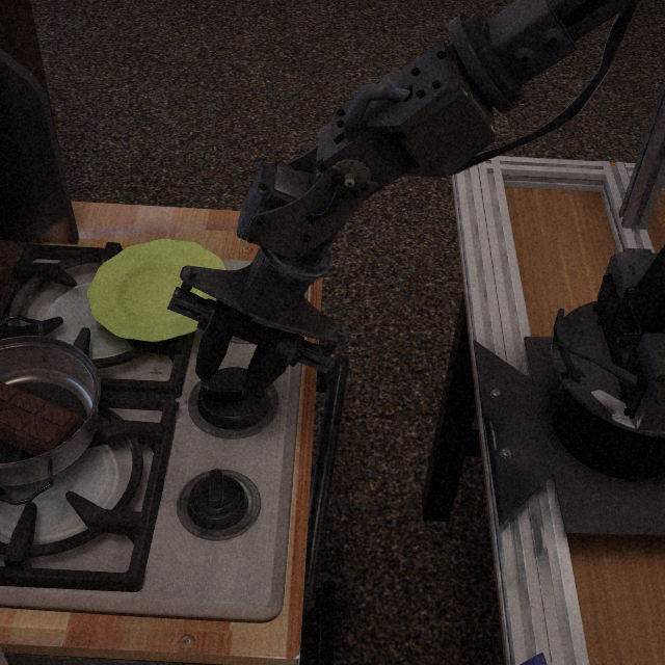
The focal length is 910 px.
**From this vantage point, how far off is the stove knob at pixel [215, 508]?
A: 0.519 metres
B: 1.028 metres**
A

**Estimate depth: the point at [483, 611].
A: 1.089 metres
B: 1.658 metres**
A

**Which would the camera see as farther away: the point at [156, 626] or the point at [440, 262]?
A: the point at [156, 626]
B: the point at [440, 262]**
B

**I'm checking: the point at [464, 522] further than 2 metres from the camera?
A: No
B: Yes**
A

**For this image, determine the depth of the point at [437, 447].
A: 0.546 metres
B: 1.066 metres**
B

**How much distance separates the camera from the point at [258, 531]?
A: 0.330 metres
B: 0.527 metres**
B

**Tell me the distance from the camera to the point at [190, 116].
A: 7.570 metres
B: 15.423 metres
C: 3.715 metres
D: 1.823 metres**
D

